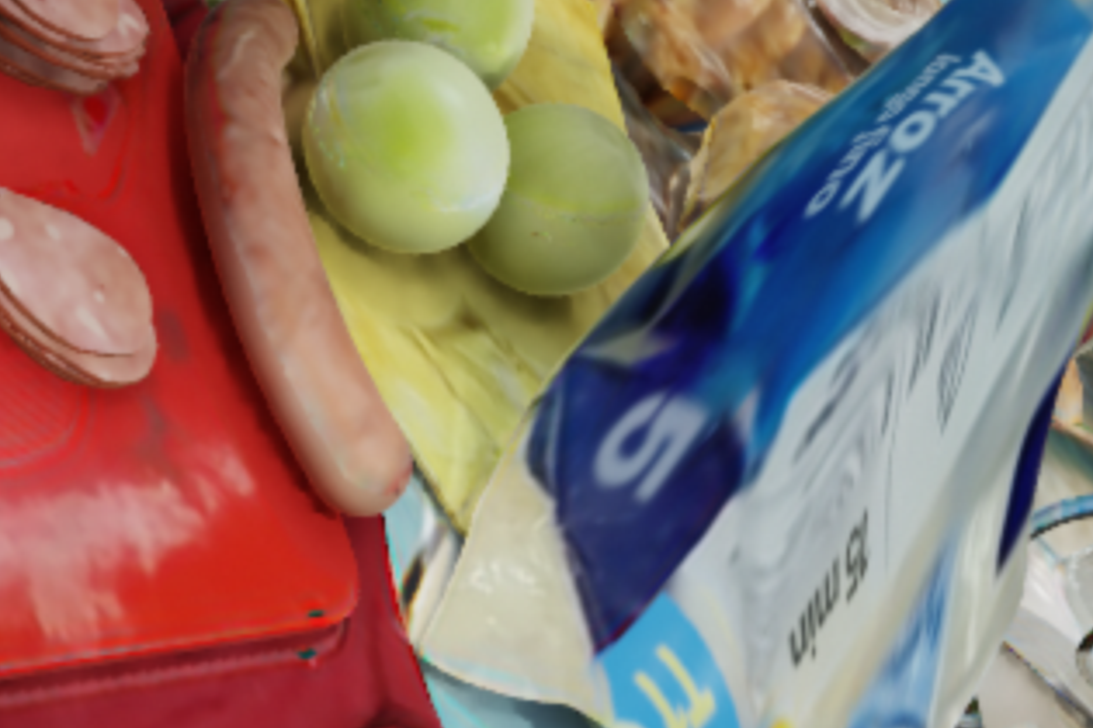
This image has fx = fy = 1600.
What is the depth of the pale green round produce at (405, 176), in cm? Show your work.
Physical size ≈ 7.1 cm
Endpoints: (405, 42), (405, 252)
Apparent size = 252 - 42 = 210 px
Depth = focal length × physical size / apparent size = 1600 × 7.1 / 210 = 54.1 cm
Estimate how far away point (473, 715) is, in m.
0.506
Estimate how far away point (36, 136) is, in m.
0.468
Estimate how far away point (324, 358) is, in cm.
46.4
